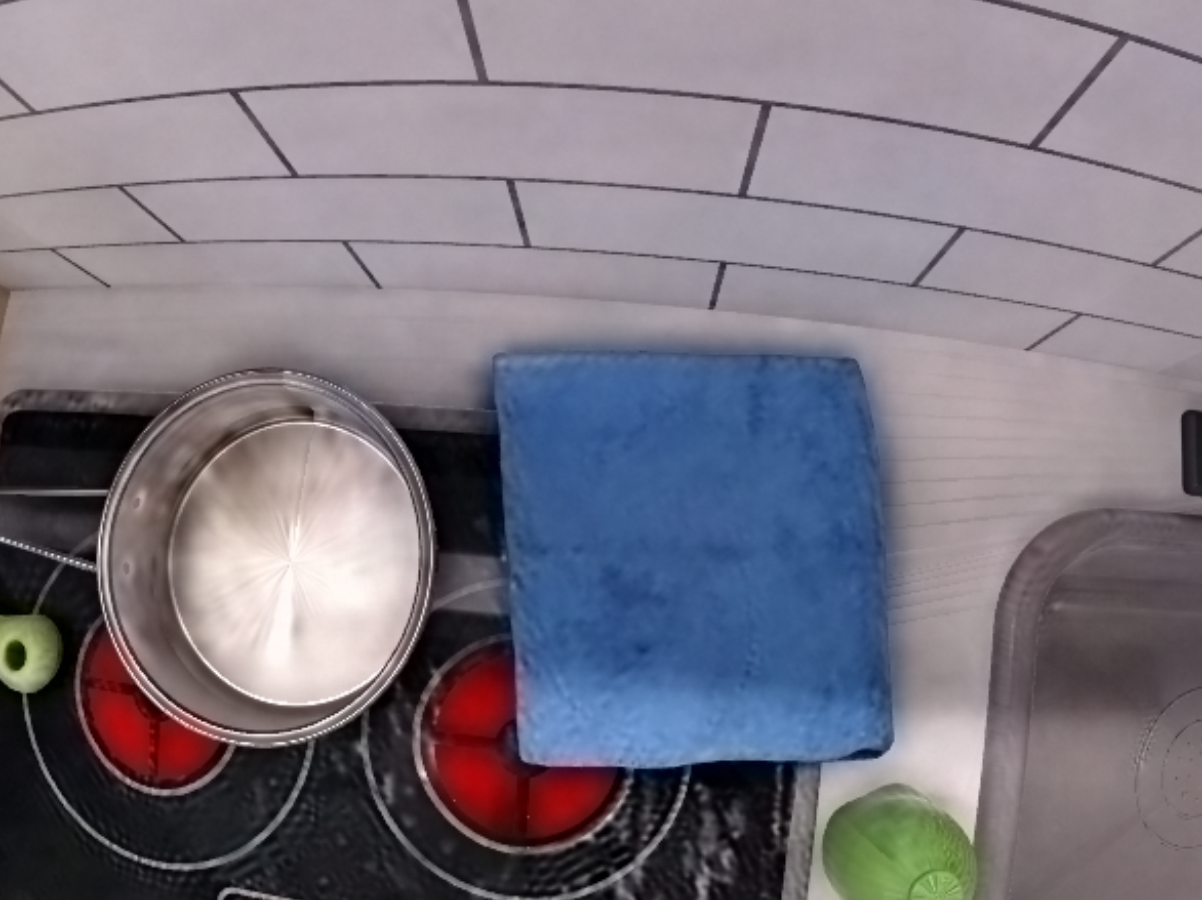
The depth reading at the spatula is 8.6 inches.
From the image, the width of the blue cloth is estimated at 4.0 inches.
